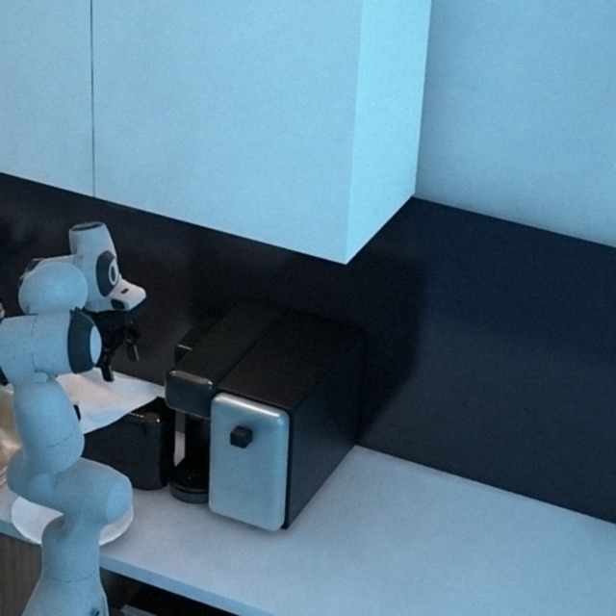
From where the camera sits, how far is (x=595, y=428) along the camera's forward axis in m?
3.811

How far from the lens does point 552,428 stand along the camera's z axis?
12.657 feet

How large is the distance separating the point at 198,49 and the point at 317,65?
0.814 ft

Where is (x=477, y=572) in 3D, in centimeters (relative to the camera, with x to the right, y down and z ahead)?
(35.3, 55.0, 373.4)

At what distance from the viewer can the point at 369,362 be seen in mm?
3990

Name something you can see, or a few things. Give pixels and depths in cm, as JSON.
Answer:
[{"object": "drip tray", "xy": [190, 485], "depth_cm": 387.9}, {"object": "boxy black appliance", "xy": [281, 460], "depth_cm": 369.7}]

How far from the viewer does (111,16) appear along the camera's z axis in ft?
11.376

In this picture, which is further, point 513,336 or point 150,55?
point 513,336

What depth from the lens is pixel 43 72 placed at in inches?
141.66

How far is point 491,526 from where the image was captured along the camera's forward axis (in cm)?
387.3

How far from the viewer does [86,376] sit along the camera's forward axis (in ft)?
12.789

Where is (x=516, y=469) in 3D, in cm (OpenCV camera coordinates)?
(45.8, 35.5, 394.8)

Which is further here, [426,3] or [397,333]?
[397,333]

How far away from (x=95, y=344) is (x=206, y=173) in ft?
1.660

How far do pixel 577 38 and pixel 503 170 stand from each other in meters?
0.334

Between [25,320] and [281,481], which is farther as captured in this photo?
[281,481]

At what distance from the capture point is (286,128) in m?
3.410

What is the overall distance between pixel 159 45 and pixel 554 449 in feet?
4.032
